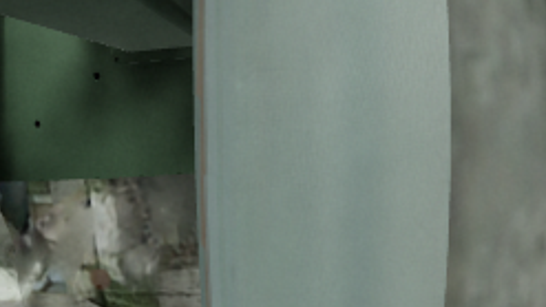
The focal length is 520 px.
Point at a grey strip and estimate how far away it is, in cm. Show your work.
Pixel: (352, 268)
Opposite edges: (192, 6), (446, 6)
Span in the image = 446 − 192 = 254 px
Actual span ≈ 6.5 cm
Distance from the camera = focal length × actual span / span in the image = 520 × 6.5 / 254 = 13.3 cm
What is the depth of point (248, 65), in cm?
12.7
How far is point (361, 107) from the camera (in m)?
0.13
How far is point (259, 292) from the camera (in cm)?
12.6
